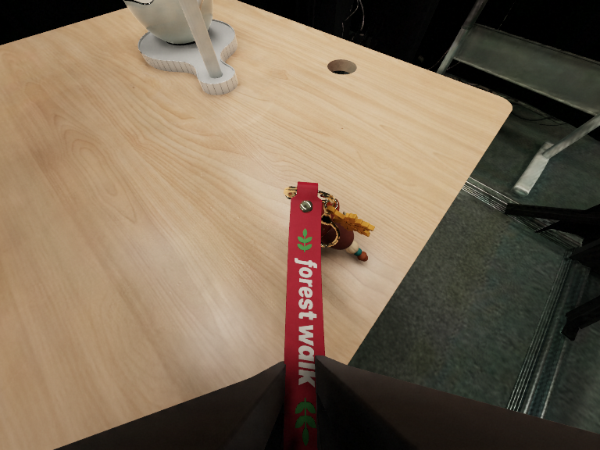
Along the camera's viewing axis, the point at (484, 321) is 72.1 centimeters out.
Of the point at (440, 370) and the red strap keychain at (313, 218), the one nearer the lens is the red strap keychain at (313, 218).
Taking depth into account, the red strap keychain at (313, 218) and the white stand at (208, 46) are 30.9 centimeters apart.
